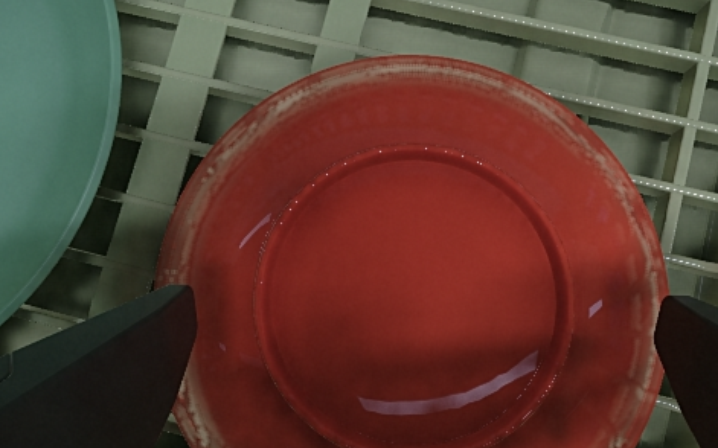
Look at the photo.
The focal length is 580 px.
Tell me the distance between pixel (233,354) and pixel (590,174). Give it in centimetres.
9.2 centimeters
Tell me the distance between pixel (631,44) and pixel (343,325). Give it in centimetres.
12.7 centimeters
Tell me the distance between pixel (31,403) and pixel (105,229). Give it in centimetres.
14.2 centimeters
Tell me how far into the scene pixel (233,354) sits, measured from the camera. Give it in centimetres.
12.8 centimeters
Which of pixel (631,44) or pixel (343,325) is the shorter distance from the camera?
pixel (343,325)
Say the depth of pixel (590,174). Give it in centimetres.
13.6 centimeters
